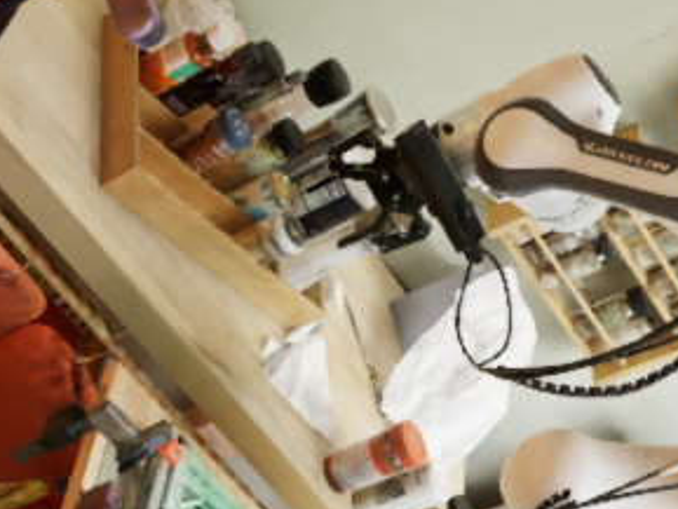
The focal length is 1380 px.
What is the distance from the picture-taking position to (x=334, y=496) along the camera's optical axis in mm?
1646

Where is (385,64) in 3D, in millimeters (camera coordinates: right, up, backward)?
(63, 257, -1884)

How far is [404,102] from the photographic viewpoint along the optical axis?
1.92m

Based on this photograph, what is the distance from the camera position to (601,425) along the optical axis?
2.23m

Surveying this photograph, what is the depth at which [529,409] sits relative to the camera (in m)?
2.22

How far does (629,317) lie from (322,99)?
1.969 feet

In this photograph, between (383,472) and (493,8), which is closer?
(383,472)

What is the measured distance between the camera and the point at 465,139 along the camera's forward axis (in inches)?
58.14

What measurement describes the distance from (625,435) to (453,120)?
0.92m

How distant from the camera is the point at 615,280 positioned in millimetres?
2054

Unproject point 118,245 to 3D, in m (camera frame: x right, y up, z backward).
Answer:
(-0.234, 0.010, -1.460)

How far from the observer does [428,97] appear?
1.91m

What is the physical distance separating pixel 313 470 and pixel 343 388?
18.0 cm

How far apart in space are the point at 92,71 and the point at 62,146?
15.0cm

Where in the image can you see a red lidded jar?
(343, 474)

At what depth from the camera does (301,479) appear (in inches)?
63.15

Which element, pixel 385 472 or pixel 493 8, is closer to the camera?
pixel 385 472
